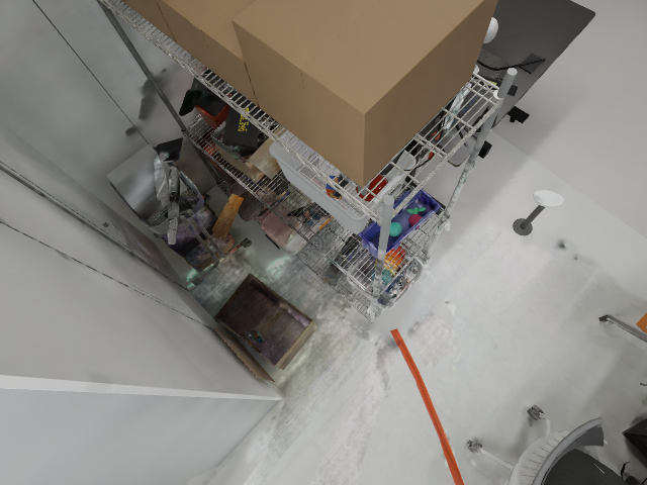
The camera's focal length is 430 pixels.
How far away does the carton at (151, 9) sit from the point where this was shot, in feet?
4.3 ft

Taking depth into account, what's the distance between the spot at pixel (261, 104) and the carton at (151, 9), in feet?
1.6 ft

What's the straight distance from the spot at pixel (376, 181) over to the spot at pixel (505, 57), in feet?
3.3 ft

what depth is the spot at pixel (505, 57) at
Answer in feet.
7.3 ft

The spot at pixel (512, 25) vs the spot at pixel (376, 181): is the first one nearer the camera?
nope

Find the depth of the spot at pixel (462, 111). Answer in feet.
6.9 ft

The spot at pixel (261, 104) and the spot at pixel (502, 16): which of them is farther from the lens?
the spot at pixel (502, 16)

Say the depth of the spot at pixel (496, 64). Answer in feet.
7.2 ft

